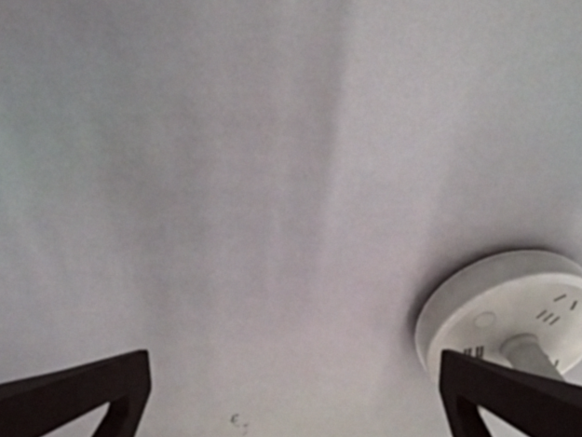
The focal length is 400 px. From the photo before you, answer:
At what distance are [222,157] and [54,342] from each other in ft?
0.551

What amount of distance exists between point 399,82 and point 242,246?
0.119m

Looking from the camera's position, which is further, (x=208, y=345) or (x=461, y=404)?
(x=208, y=345)

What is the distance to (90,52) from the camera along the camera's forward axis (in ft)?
0.565

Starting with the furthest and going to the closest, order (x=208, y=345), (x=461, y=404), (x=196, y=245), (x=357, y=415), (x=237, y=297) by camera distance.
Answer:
1. (x=357, y=415)
2. (x=208, y=345)
3. (x=237, y=297)
4. (x=196, y=245)
5. (x=461, y=404)

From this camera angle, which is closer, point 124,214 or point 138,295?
point 124,214

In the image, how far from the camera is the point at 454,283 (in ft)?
0.779

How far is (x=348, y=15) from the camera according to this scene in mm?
170

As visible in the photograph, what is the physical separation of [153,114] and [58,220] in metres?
0.079

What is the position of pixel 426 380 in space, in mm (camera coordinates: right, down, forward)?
(108, 128, 311)

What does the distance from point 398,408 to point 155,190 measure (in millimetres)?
263

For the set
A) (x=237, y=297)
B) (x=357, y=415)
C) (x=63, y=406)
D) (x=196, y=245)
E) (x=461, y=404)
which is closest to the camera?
(x=63, y=406)

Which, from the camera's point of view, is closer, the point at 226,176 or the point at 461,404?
the point at 461,404

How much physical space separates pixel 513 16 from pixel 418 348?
0.196m

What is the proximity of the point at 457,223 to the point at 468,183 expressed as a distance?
0.026 m

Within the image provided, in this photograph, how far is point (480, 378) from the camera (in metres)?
0.092

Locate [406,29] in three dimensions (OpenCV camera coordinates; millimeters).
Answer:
(50, -82, 174)

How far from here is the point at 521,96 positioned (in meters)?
0.193

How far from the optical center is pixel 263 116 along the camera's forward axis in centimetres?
19.0

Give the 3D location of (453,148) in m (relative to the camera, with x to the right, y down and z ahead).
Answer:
(0.084, -0.036, 0.205)

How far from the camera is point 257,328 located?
0.265m

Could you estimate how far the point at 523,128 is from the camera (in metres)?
0.202

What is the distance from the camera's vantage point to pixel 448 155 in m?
0.207
